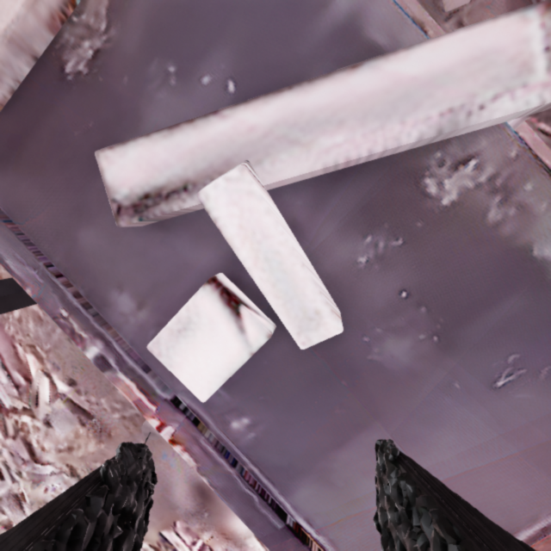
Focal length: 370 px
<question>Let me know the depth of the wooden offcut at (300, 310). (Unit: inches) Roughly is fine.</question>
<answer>It's roughly 9 in from the lens.</answer>
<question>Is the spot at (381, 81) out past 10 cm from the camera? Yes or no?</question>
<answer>Yes.</answer>
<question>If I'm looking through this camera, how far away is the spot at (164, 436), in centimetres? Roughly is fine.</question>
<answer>28 cm.</answer>
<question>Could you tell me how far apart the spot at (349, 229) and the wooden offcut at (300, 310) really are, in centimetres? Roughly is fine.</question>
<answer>It comes to 6 cm.</answer>
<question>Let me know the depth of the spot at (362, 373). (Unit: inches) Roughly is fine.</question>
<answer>About 10 in from the camera.</answer>
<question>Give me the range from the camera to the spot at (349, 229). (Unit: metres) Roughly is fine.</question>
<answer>Close to 0.24 m.</answer>
